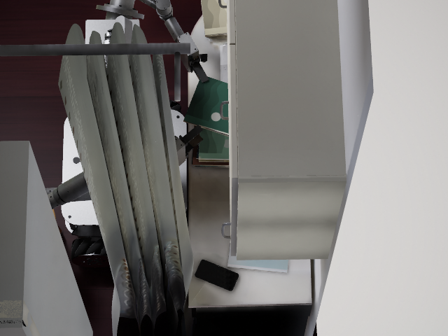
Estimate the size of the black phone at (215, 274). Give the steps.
Physical size ≈ 14.5 cm
Endpoints: (198, 267), (235, 283)
Apparent size = sqrt((235 - 198)^2 + (283 - 267)^2) = 40 px
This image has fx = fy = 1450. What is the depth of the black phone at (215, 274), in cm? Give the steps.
Depth = focal length * physical size / apparent size = 1450 * 14.5 / 40 = 525.6 cm
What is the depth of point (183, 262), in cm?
462.7
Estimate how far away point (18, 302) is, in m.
3.464
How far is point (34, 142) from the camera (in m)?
6.083
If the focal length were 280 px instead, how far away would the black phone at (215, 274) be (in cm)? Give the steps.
Depth = focal length * physical size / apparent size = 280 * 14.5 / 40 = 101.5 cm
